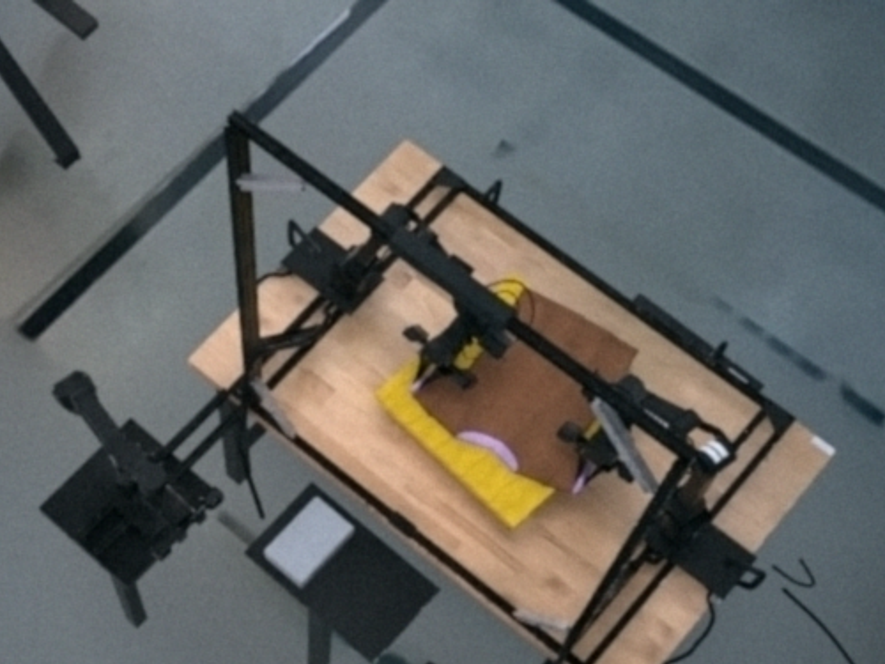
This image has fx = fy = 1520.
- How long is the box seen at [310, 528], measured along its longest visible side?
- About 0.17 metres.
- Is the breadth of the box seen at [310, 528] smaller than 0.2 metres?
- Yes.
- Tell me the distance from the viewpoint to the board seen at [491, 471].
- Its depth is about 3.23 metres.
